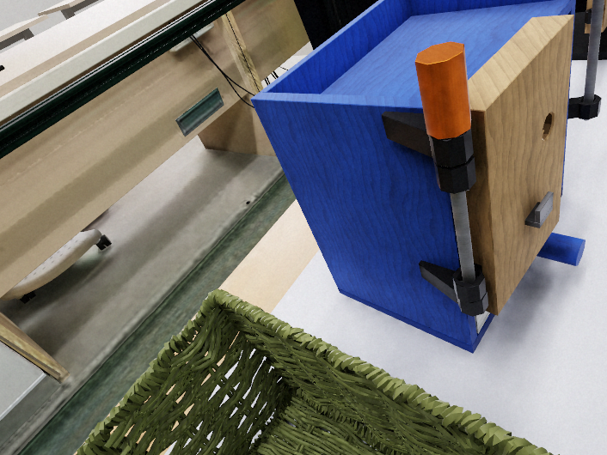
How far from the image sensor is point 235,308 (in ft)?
0.68

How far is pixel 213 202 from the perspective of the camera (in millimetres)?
1769

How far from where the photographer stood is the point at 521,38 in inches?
7.10

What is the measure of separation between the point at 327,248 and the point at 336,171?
87 mm

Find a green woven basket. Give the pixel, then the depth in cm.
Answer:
(482, 451), 13.6 cm

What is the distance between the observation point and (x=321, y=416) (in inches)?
10.35

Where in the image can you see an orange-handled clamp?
[441,88]

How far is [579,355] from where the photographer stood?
24.6 cm

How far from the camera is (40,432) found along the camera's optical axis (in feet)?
3.83

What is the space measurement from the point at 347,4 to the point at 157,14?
0.62 m

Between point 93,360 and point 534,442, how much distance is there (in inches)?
54.35

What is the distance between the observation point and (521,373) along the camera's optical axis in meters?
0.25

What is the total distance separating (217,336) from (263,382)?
0.184 feet

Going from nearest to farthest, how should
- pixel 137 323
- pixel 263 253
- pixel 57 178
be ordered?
pixel 263 253 < pixel 57 178 < pixel 137 323

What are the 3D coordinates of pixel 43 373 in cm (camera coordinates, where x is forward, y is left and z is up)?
(122.0, 75.8, -42.8)

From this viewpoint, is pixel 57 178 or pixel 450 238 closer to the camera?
pixel 450 238

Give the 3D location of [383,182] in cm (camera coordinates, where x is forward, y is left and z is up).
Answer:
(21.0, -4.1, 2.3)

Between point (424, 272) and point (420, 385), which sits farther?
point (420, 385)

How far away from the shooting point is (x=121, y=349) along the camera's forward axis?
1300 millimetres
